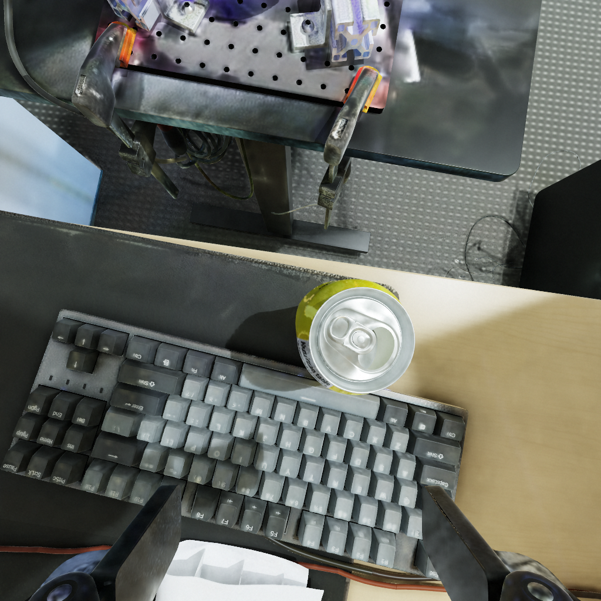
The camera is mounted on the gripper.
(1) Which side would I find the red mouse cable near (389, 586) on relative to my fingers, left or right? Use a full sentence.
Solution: Aligning the TCP with the red mouse cable near (389, 586) requires a shift to the right.
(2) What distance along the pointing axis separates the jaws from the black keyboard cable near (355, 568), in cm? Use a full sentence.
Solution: The approach-axis offset between the TCP and the black keyboard cable near (355, 568) is 13.5 cm.
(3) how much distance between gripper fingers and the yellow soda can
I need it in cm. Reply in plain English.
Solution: Distance from the fingertips to the yellow soda can: 6.5 cm.
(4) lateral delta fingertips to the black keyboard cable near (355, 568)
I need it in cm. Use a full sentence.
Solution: Lining my fingers up with the black keyboard cable near (355, 568) takes a sideways move of 4.6 cm right.
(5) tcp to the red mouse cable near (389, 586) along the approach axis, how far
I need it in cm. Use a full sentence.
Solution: For the fingertips to be even with the red mouse cable near (389, 586), the arm must advance 13.2 cm.
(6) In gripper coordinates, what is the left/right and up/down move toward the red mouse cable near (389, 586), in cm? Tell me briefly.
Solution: You'd move 7.4 cm right and 16.1 cm down.
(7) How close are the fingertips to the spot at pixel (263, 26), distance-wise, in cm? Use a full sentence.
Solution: The Euclidean distance from the gripper fingertips to the spot at pixel (263, 26) is 41.0 cm.
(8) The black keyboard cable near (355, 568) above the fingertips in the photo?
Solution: No.
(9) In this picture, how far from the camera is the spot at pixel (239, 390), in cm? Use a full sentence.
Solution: The depth at the spot at pixel (239, 390) is 23.8 cm.
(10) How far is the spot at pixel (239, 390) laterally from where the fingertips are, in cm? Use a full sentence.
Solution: The left/right gap between the gripper fingers and the spot at pixel (239, 390) measures 5.0 cm left.
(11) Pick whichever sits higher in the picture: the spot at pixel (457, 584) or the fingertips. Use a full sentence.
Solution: In the picture, the fingertips appear higher than the spot at pixel (457, 584).
